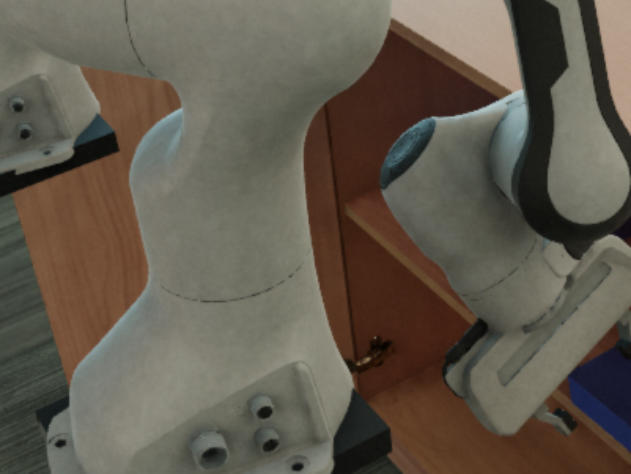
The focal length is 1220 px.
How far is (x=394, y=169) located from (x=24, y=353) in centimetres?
153.2

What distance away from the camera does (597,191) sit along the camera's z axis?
905mm

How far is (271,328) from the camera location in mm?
798

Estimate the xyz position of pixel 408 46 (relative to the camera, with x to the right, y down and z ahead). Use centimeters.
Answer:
(13.3, -27.3, 173.8)

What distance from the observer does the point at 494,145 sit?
994 millimetres

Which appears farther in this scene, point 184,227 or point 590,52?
point 590,52

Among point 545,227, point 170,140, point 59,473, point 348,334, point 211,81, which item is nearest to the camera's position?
point 211,81

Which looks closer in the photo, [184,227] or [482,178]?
[184,227]

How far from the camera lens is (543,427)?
1.974 m

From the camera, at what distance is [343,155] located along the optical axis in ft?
5.824

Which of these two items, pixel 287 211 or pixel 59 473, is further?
pixel 59 473

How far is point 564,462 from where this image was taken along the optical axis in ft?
6.275

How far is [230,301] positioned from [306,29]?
0.718 ft

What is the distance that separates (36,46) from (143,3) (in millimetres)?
103

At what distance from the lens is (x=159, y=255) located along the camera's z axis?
77.5 cm

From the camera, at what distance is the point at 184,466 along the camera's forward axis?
81.9 centimetres

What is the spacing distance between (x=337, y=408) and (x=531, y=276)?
0.240 metres

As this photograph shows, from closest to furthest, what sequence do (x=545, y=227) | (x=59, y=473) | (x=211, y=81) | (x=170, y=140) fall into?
(x=211, y=81) → (x=170, y=140) → (x=59, y=473) → (x=545, y=227)

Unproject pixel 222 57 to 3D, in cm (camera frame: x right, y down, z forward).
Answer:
(-5.0, -9.6, 64.8)

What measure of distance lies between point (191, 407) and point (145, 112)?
0.888 m

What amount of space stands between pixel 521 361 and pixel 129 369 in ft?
1.265

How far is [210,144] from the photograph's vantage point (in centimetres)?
69.4

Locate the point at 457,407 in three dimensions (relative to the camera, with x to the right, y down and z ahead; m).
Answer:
(0.233, 0.278, 2.029)
